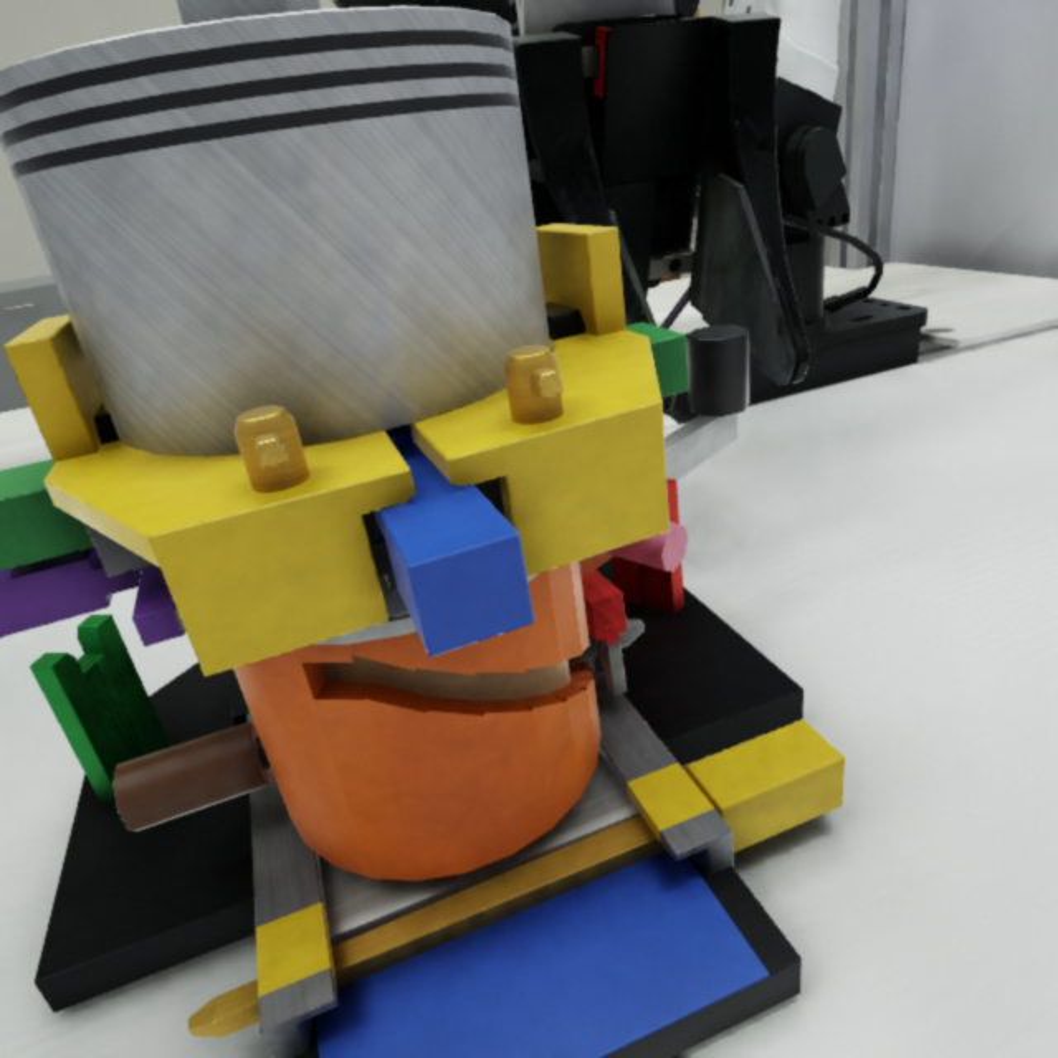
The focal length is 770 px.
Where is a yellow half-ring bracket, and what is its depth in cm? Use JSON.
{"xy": [548, 457], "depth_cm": 11.1}
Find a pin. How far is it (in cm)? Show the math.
Pixel: (174, 772)
Edges: (179, 744), (201, 810)
Size in pixels = √((201 - 179)² + (810 - 744)²) = 70 px
Physical size ≈ 1.6 cm
Distance from the camera = focal length · physical size / size in pixels = 770 · 1.6 / 70 = 17.6 cm
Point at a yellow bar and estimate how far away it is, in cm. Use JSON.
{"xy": [435, 924], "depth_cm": 16.1}
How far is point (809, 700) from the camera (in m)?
0.232
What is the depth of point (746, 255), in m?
0.276
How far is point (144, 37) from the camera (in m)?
0.094
